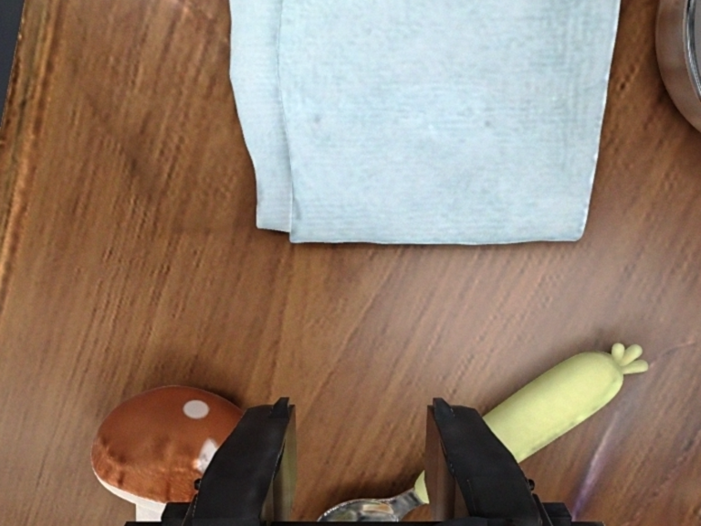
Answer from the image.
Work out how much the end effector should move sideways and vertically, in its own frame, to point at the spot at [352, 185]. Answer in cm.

Left 0.2 centimeters, then up 6.2 centimeters.

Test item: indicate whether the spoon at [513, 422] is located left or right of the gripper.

Right.

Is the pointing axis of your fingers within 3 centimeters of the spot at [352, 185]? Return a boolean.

False

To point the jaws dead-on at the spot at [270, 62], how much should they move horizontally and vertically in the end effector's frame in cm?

Left 2.9 centimeters, then up 10.1 centimeters.

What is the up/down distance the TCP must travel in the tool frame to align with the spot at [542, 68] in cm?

Up 10.0 centimeters.

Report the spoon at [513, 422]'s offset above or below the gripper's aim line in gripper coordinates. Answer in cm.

Down 2.5 centimeters.

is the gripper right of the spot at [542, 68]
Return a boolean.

False

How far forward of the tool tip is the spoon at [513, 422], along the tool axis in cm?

5.4 centimeters.

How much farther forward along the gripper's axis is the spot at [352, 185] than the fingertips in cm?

5.5 centimeters.

